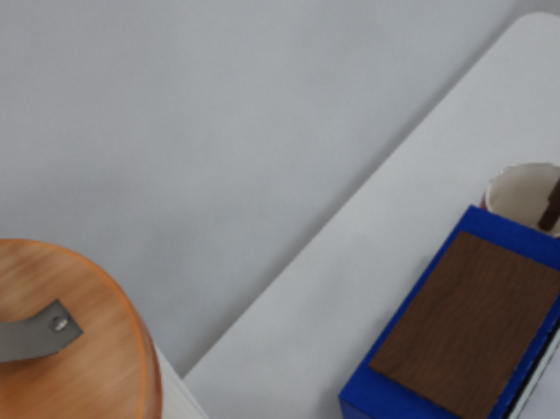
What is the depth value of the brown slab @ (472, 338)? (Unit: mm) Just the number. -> 413
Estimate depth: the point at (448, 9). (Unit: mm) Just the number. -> 657
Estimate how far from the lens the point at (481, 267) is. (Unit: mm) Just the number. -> 446
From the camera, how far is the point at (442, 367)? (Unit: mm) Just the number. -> 404
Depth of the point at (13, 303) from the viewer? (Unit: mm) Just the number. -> 240
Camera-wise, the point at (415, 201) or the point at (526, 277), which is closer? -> point at (526, 277)
